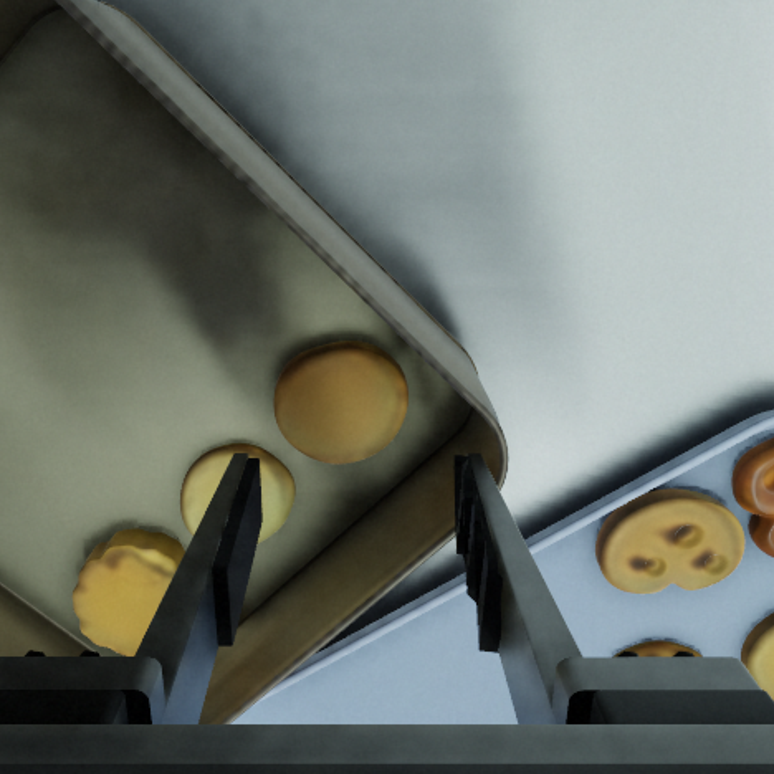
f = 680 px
The gripper is lined up with the brown round cookie at x=371, y=391 once it moves zero centimetres right and one centimetre up.
Relative to the end effector, point x=4, y=635 falls on the left.
For the tool tip to get to the light brown pretzel cookie at x=678, y=535, move it eleven centimetres right, four centimetres down and five centimetres forward.
The gap from the gripper tips to point x=66, y=447 is around twelve centimetres.
The straight-line distance between the gripper tips and point x=220, y=460 is seven centimetres.
The fingertips would come level with the brown round cookie at x=371, y=391 after a forward move of four centimetres.
To face point x=4, y=635 head-on, the arm should shift in its camera frame down.
